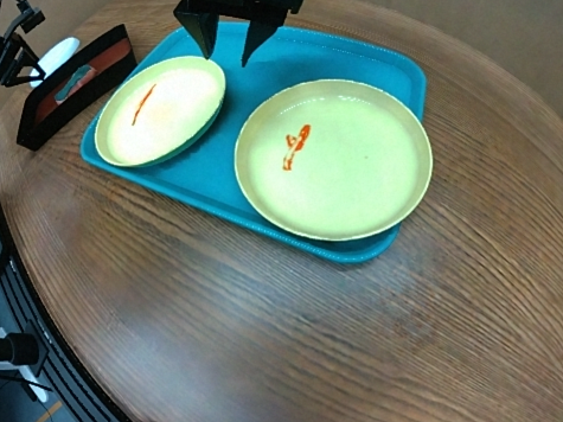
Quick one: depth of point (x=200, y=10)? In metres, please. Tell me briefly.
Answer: From where the picture was taken, point (x=200, y=10) is about 0.146 meters away.
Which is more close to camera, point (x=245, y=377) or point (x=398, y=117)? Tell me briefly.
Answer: Comparing point (x=245, y=377) and point (x=398, y=117), the smaller distance from the camera belongs to point (x=245, y=377).
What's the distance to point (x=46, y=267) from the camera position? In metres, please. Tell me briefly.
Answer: Measured from the camera, point (x=46, y=267) is 0.245 meters away.
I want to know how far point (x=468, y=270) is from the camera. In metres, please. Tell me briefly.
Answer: Seen from the camera, point (x=468, y=270) lies at a depth of 0.210 meters.
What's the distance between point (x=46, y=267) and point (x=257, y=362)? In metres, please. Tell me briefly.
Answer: distance from point (x=46, y=267) to point (x=257, y=362) is roughly 0.297 meters
